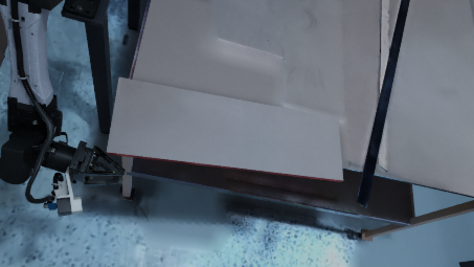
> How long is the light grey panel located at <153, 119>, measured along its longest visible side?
604 mm.
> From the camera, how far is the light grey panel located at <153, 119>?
833 mm.
